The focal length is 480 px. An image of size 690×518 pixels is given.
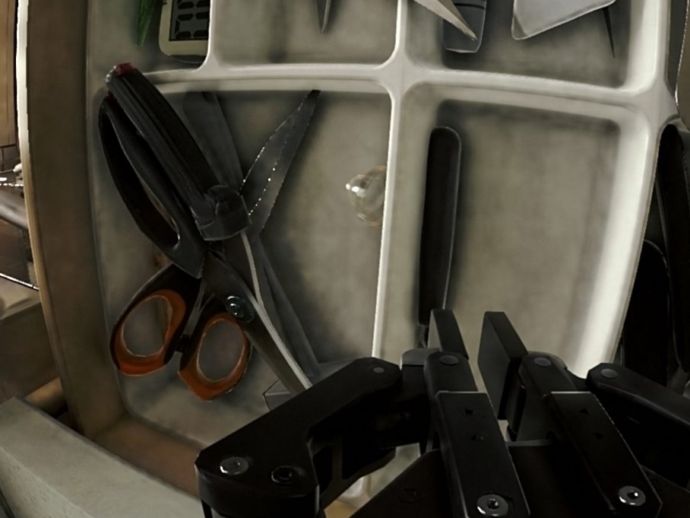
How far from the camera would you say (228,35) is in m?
0.211

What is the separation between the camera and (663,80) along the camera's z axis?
137 mm

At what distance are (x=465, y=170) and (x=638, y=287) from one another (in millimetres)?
99

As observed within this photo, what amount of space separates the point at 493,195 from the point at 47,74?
247mm

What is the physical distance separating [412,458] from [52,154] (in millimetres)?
279

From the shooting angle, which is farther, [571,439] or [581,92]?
[581,92]

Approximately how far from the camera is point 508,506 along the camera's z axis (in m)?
0.066

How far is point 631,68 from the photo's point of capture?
167mm

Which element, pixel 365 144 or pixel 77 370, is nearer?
pixel 365 144

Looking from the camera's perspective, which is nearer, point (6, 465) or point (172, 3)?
point (6, 465)

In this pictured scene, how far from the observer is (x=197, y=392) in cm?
30.8

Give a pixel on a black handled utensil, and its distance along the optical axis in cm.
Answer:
(433, 271), 22.7 cm

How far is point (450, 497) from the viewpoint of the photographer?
0.075m

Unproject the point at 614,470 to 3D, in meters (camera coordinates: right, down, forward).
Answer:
(0.048, 0.037, 0.071)

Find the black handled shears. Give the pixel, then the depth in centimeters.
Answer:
[164,149], 21.3 centimeters

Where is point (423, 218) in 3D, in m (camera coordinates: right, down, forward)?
(0.037, -0.019, 0.223)

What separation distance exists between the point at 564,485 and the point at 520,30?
0.532ft

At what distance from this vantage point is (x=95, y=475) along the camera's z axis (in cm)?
19.9

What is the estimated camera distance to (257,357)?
30.8 centimetres
